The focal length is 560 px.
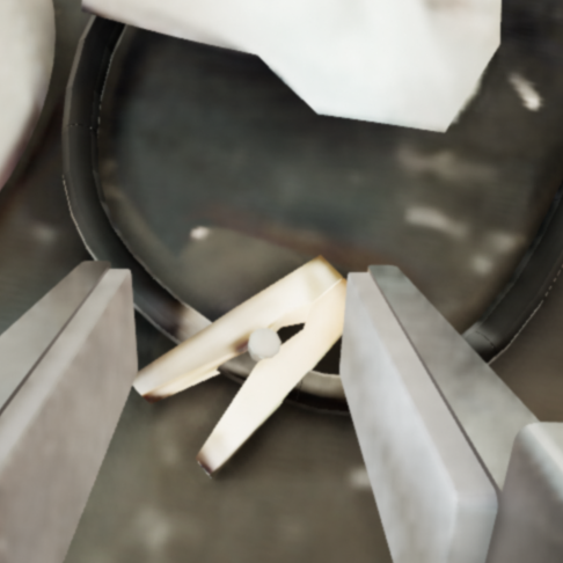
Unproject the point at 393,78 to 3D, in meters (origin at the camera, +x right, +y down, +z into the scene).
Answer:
(0.015, -0.028, 0.080)

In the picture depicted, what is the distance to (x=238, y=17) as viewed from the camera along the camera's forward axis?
0.09 meters

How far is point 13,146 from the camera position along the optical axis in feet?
0.37

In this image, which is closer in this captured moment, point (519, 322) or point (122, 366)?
point (122, 366)

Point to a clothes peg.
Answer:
(313,295)

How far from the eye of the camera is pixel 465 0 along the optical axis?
3.19 inches

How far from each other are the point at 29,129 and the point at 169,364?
0.207 ft

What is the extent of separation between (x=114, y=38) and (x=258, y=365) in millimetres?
78

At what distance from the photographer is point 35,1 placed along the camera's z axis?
0.11m

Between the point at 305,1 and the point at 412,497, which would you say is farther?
the point at 305,1

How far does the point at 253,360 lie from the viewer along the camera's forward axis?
0.10 meters

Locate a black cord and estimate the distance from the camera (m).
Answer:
[560,240], 0.110 m

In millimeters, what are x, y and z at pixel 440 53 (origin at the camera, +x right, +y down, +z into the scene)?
(23, -32, 82)

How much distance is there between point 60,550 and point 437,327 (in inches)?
1.79

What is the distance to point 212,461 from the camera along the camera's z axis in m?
0.09

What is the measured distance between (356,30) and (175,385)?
0.06 meters

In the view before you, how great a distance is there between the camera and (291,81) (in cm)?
8.8

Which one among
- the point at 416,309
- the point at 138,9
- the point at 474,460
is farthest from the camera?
the point at 138,9

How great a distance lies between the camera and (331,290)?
0.326 feet
